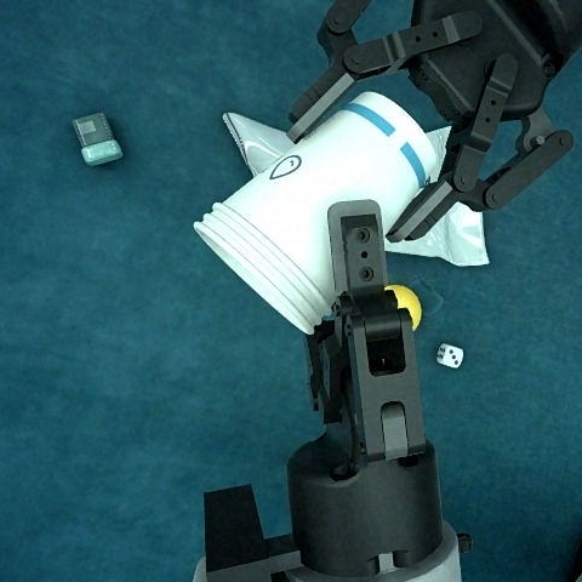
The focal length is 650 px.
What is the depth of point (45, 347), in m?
0.49
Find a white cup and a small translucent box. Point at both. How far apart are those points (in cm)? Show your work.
White cup: at (348, 158), depth ~ 28.4 cm
Small translucent box: at (100, 138), depth ~ 47.3 cm
Difference across the image ~ 20.0 cm
Depth difference = 47.3 - 28.4 = 18.9 cm
Total distance = sqrt(difference across the image**2 + depth difference**2) = sqrt(20.0**2 + 18.9**2) = 27.5 cm
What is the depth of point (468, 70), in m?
0.32
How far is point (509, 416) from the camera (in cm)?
60.1
